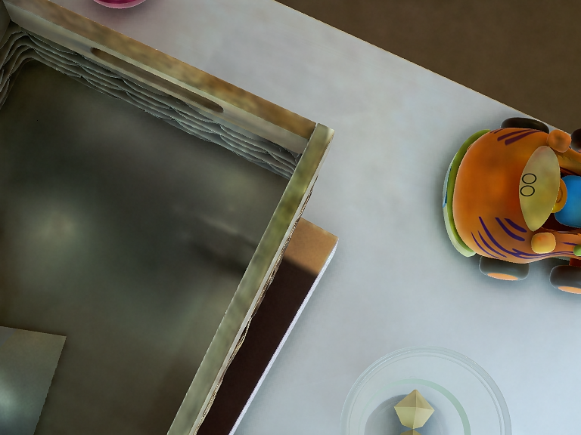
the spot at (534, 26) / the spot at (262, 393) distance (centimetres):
127
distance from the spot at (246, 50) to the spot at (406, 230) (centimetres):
15
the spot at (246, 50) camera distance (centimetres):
109
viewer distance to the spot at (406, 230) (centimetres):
108
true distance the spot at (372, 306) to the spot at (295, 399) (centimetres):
7
